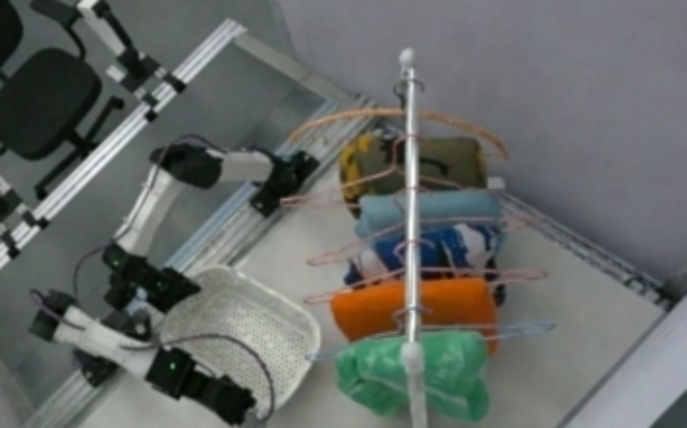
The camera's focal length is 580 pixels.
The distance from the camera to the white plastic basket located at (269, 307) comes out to 4.4 ft.
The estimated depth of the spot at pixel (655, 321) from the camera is 4.1 ft.
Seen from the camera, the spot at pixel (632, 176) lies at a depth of 3.8 ft.
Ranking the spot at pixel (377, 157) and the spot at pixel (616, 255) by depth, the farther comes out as the spot at pixel (616, 255).
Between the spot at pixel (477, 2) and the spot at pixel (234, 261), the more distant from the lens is the spot at pixel (234, 261).
